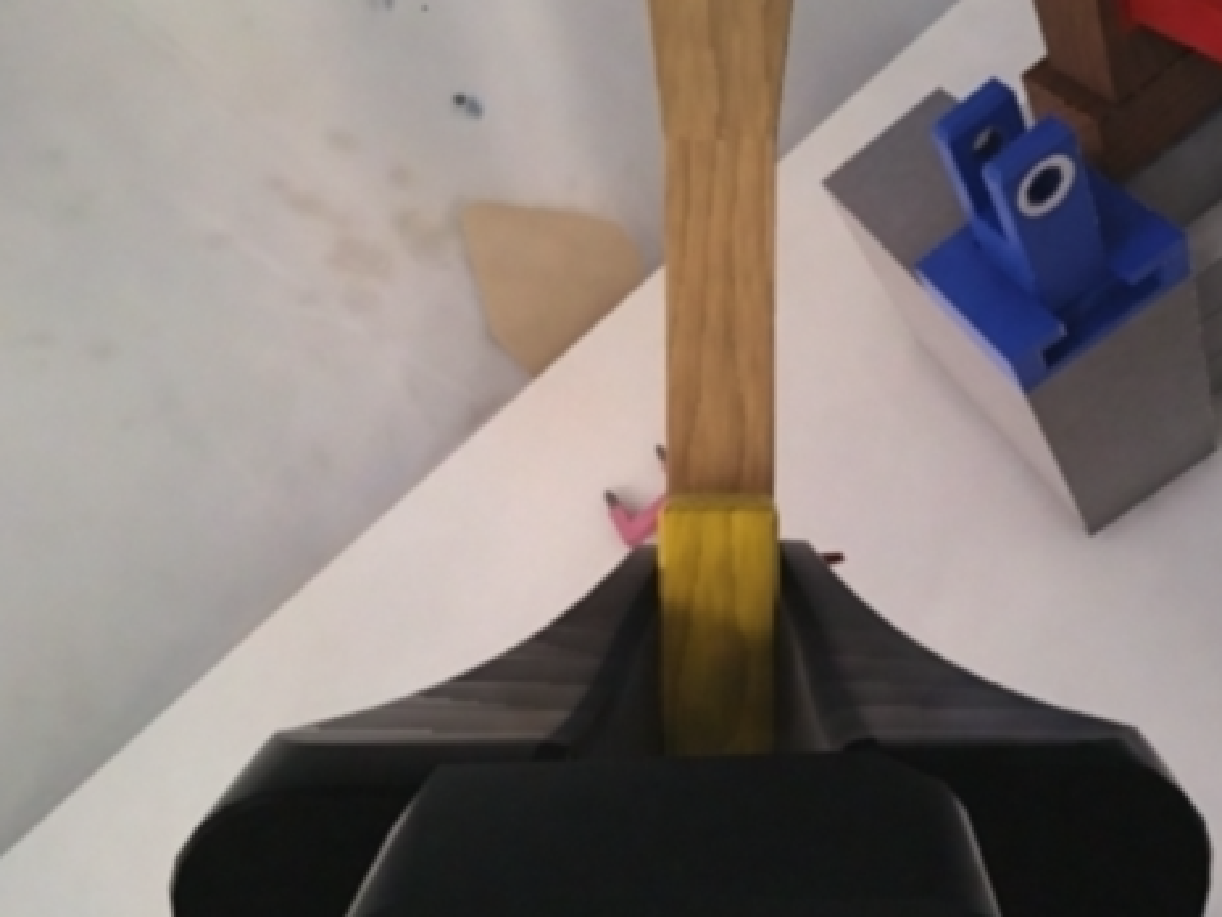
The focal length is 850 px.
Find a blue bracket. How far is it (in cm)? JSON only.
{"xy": [1046, 217], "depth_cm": 20.6}
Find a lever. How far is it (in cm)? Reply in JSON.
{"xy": [722, 272], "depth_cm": 10.8}
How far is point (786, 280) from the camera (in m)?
0.46
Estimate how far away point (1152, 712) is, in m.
0.28
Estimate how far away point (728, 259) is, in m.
0.11
